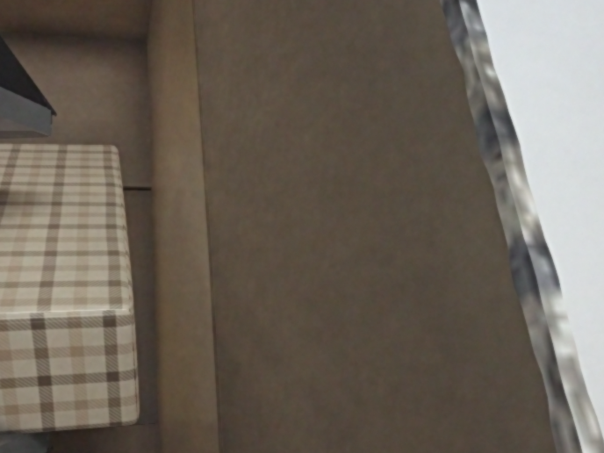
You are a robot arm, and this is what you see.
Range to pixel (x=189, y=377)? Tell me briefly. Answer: Depth: 151 mm.
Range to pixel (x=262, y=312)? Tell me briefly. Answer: Depth: 108 mm.
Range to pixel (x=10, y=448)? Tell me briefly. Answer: Depth: 136 mm.
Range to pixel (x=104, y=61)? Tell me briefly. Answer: Depth: 260 mm.
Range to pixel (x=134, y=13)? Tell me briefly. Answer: Depth: 256 mm.
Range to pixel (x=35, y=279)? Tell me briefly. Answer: Depth: 139 mm.
